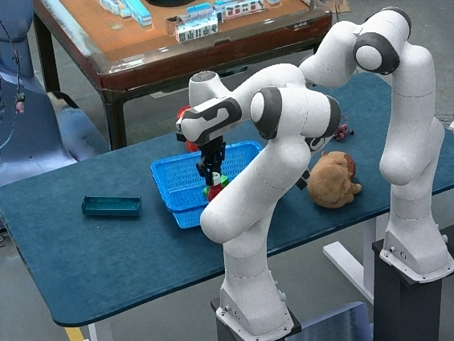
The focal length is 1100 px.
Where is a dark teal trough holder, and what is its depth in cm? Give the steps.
Position in the image: (116, 204)
Endpoints: (81, 204), (142, 205)
Apparent span = √((142 − 81)² + (205 − 204)²) = 61 px
True span ≈ 18.1 cm
Distance = focal length × true span ÷ apparent span = 1100 × 18.1 ÷ 61 = 326.4 cm
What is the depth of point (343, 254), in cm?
419.5
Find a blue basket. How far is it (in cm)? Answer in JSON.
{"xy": [180, 215], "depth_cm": 319.8}
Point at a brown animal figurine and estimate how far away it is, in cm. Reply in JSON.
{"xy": [330, 191], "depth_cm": 323.7}
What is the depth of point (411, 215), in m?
2.976
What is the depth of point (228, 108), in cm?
270.1
